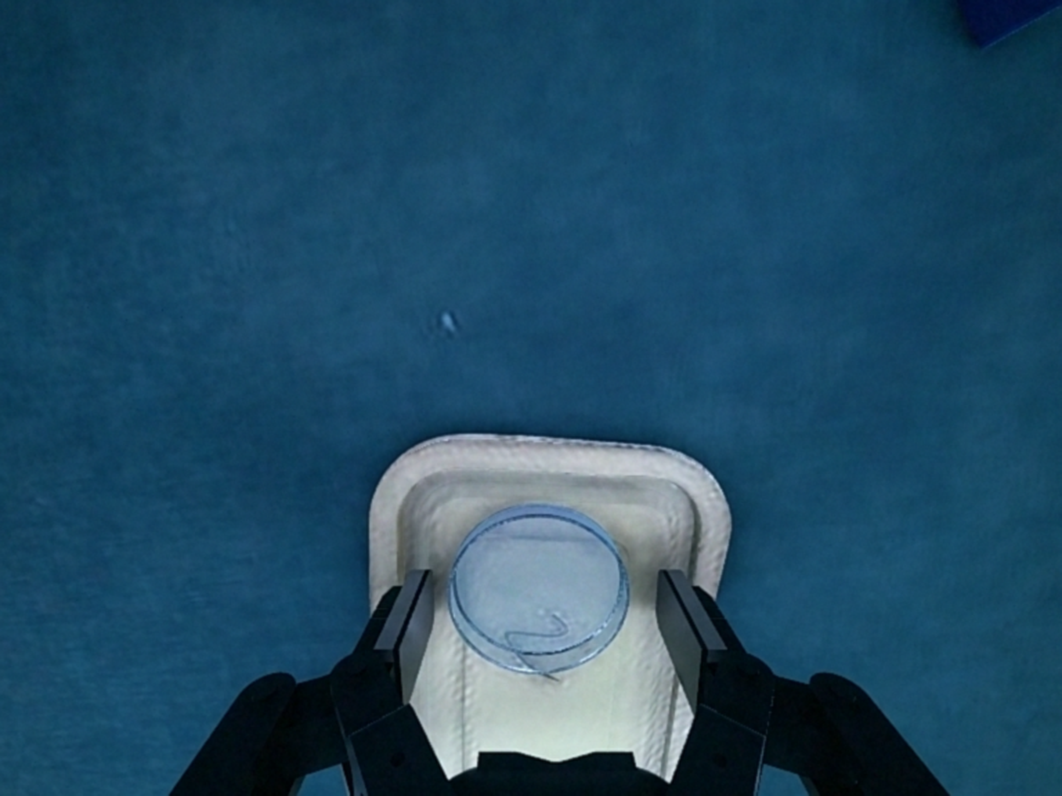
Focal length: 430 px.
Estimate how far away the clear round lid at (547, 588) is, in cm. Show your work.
Actual span: about 6.3 cm
Endpoints: (448, 588), (629, 588)
Apparent span = 629 - 448 = 181 px
Depth = focal length * actual span / apparent span = 430 * 6.3 / 181 = 15.0 cm
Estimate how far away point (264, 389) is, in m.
0.143
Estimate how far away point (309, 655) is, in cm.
16.6
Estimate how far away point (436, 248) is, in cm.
13.3
